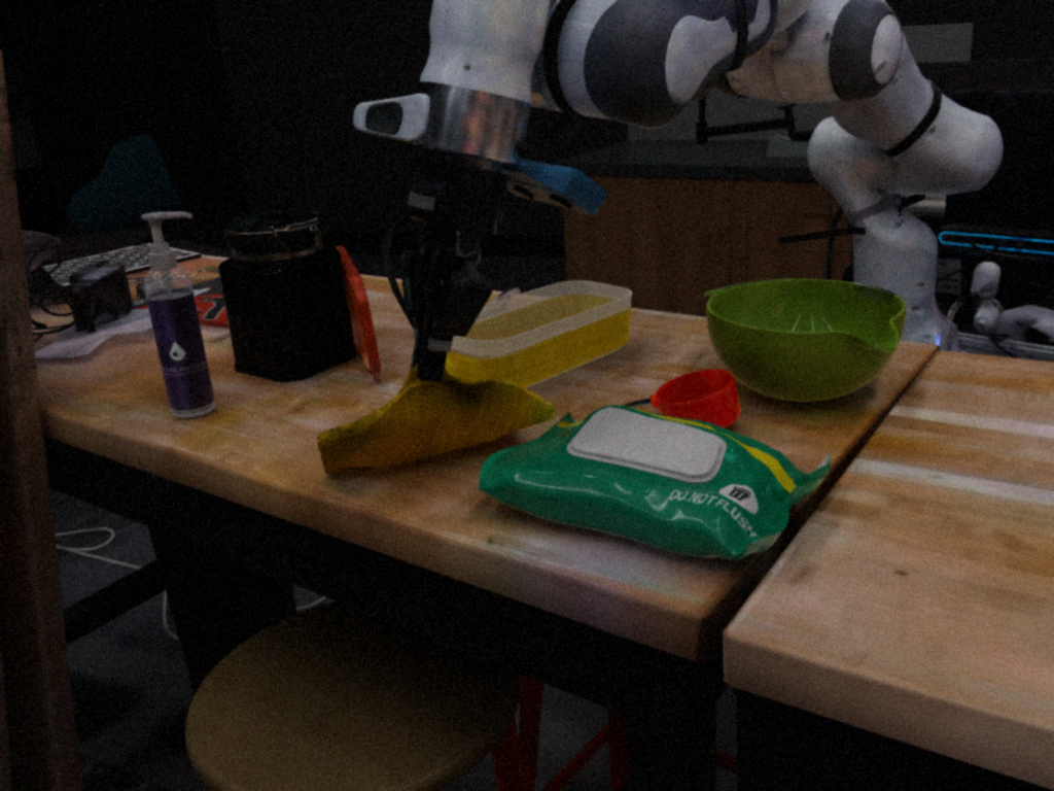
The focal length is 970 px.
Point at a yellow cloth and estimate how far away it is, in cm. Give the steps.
Pixel: (363, 445)
Endpoints: (318, 436), (520, 386)
Size in pixels = √((520 - 318)² + (436 - 386)²) = 208 px
True size ≈ 17.6 cm
Depth = focal length · true size / size in pixels = 970 · 17.6 / 208 = 82.1 cm
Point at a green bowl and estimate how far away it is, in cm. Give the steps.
Pixel: (813, 343)
Endpoints: (710, 339), (899, 339)
Size in pixels = 899 - 710 = 189 px
True size ≈ 17.2 cm
Depth = focal length · true size / size in pixels = 970 · 17.2 / 189 = 88.3 cm
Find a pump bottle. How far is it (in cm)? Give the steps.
Pixel: (168, 323)
Endpoints: (164, 270), (194, 416)
Size in pixels = √((194 - 164)² + (416 - 270)²) = 149 px
True size ≈ 15.5 cm
Depth = focal length · true size / size in pixels = 970 · 15.5 / 149 = 100.9 cm
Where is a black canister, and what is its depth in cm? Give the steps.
Pixel: (292, 340)
Endpoints: (272, 210), (299, 381)
Size in pixels = √((299 - 272)² + (381 - 210)²) = 173 px
True size ≈ 19.4 cm
Depth = focal length · true size / size in pixels = 970 · 19.4 / 173 = 108.8 cm
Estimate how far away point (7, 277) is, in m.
1.018
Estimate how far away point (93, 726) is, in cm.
208.9
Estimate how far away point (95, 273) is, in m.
1.398
